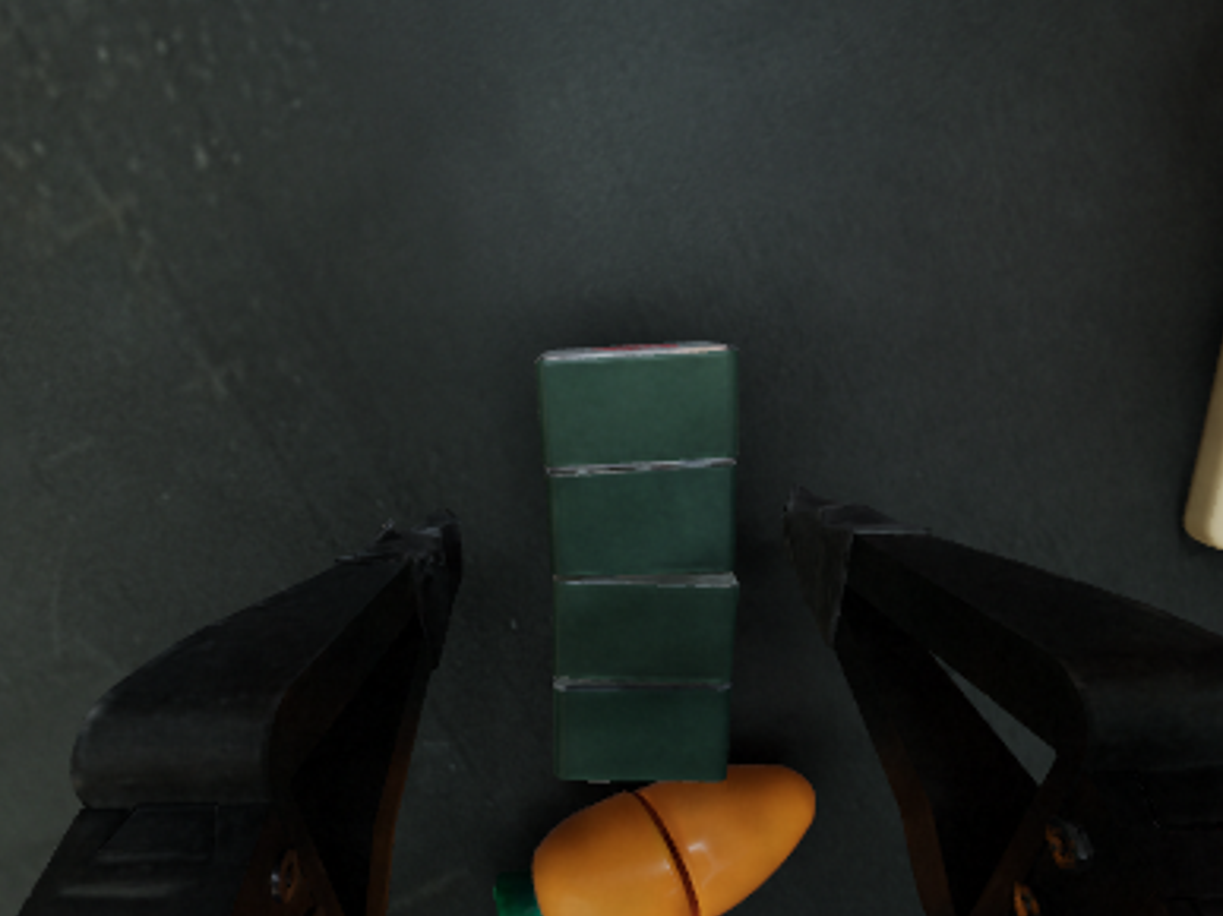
Prompt: Exceeds 0.9 cm in width: the dark green block seen at (x=633, y=541)? Format: JSON
Response: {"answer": true}

Prompt: How long is it, the dark green block seen at (x=633, y=541), in cm? Format: JSON
Response: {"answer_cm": 3.6}

